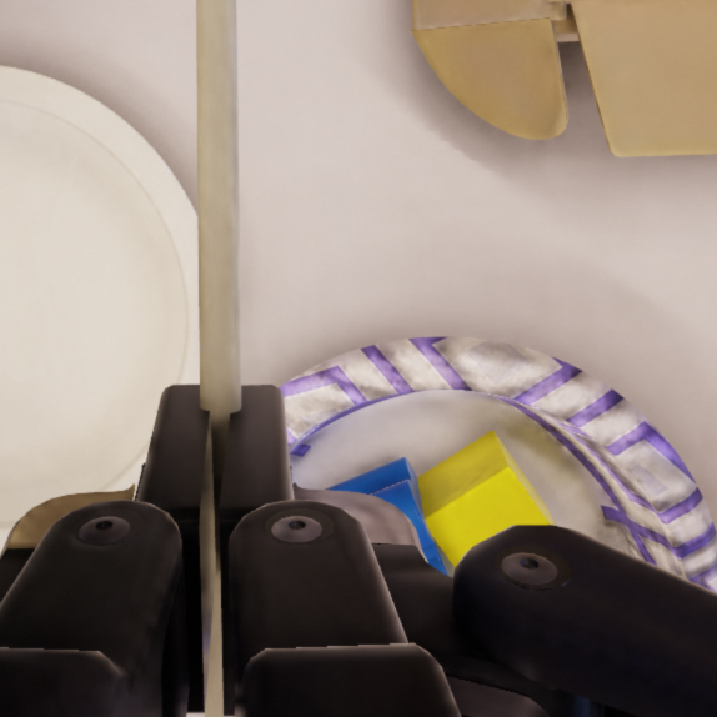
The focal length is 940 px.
Point (x=181, y=497) to point (x=91, y=113), how far?
A: 19.5 centimetres
B: 6.4 centimetres
C: 11.2 centimetres
A

Depth estimate for point (x=91, y=113), please.
A: 2.5 centimetres
B: 25.8 centimetres
C: 5.4 centimetres
D: 11.8 centimetres
B

So how far away from us is point (x=592, y=510) in this picture?
A: 9.0 centimetres
B: 16.5 centimetres
C: 30.3 centimetres
D: 4.9 centimetres
C

